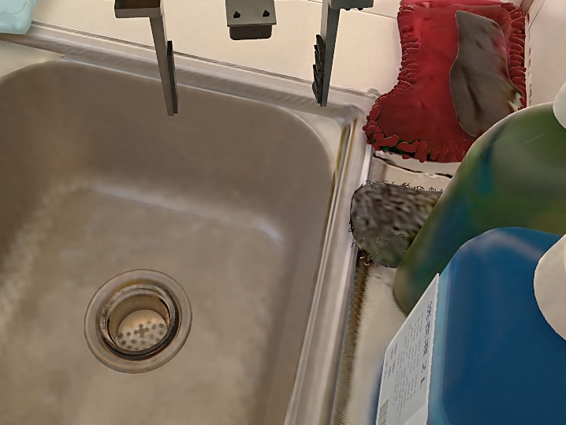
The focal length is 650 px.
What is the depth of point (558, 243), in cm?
24.9
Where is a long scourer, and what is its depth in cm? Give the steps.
Pixel: (386, 236)
Edge pixels: (385, 267), (399, 185)
Apparent size = sqrt((399 - 385)**2 + (267 - 185)**2) = 83 px
Actual size ~ 7.1 cm
Depth = focal length * actual size / apparent size = 650 * 7.1 / 83 = 55.6 cm
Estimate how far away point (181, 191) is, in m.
0.752
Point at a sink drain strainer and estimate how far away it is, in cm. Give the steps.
Pixel: (138, 315)
Edge pixels: (100, 320), (175, 320)
Apparent size = 175 - 100 = 75 px
Actual size ~ 7.7 cm
Depth = focal length * actual size / apparent size = 650 * 7.7 / 75 = 66.7 cm
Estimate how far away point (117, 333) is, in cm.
71.2
